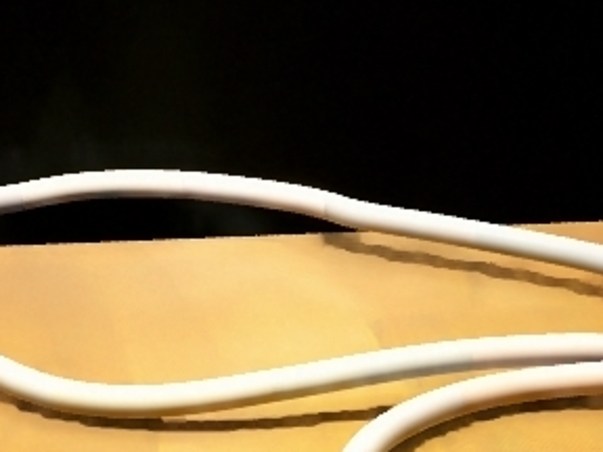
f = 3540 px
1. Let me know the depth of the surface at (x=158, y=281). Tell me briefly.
Measured from the camera, the surface at (x=158, y=281) is 112.6 cm away.
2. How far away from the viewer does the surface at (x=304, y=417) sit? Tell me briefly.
The distance between the lens and the surface at (x=304, y=417) is 99.8 cm.
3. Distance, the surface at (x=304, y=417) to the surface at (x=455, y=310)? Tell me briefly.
The estimated distance from the surface at (x=455, y=310) to the surface at (x=304, y=417) is 11.3 cm.
